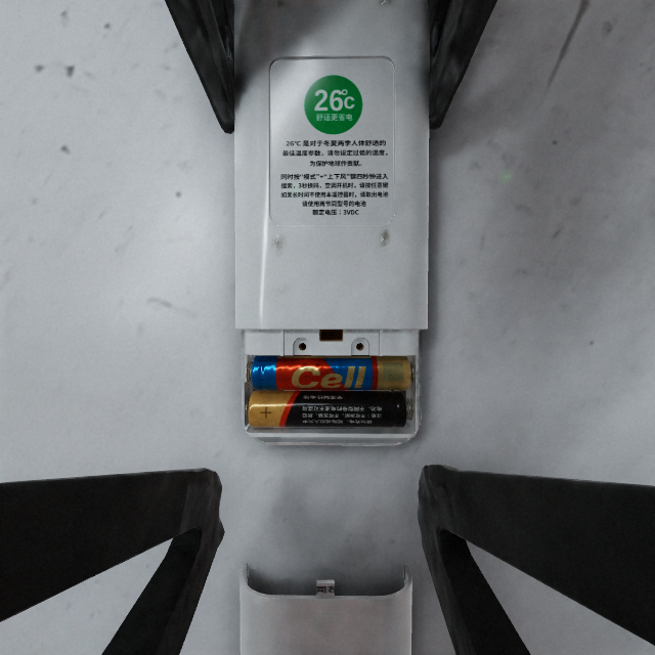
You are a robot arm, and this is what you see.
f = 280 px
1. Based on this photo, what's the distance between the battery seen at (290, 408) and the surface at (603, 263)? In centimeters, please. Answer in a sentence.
In the real scene, the battery seen at (290, 408) and the surface at (603, 263) are separated by 10.9 cm, point to point.
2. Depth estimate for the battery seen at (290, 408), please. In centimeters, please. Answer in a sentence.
The battery seen at (290, 408) sits 7.6 cm from the camera.
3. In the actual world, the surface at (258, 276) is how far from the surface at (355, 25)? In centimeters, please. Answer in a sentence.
The Euclidean distance from the surface at (258, 276) to the surface at (355, 25) measures 6.8 cm.
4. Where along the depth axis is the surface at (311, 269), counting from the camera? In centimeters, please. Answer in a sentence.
The surface at (311, 269) has a depth from the camera of 7.2 cm.
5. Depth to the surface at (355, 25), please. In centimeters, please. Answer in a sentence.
The distance from the camera to the surface at (355, 25) is 7.1 cm.
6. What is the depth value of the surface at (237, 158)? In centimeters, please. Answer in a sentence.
Seen from the camera, the surface at (237, 158) lies at a depth of 7.6 cm.
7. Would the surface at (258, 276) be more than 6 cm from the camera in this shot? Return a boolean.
true
